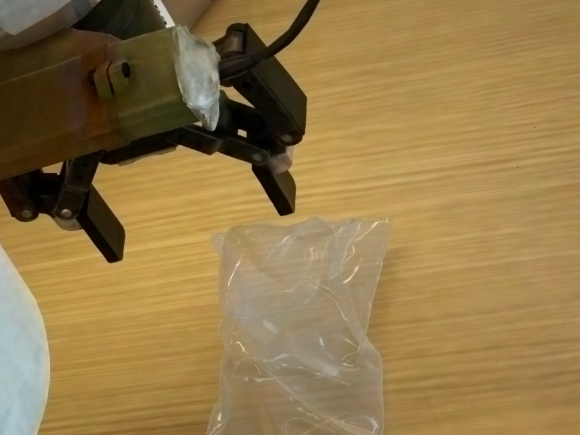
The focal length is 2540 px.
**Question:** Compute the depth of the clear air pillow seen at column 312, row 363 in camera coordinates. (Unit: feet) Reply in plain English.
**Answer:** The depth of the clear air pillow seen at column 312, row 363 is 4.2ft.

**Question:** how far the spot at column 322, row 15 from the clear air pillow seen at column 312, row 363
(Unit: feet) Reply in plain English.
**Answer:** The spot at column 322, row 15 and the clear air pillow seen at column 312, row 363 sit about 0.9ft from each other.

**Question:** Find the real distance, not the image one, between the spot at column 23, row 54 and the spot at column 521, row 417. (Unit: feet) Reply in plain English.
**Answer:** Measured in 3D, the distance from the spot at column 23, row 54 to the spot at column 521, row 417 is 1.2ft.

